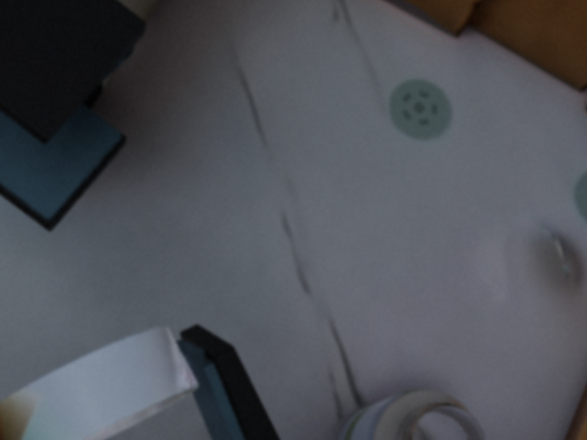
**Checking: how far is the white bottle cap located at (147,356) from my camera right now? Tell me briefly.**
It's roughly 19.6 cm from the lens.

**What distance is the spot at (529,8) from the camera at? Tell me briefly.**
54.2 cm or so.

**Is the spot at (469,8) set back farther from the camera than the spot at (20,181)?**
Yes

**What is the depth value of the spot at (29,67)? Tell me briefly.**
It's roughly 19.1 cm from the lens.

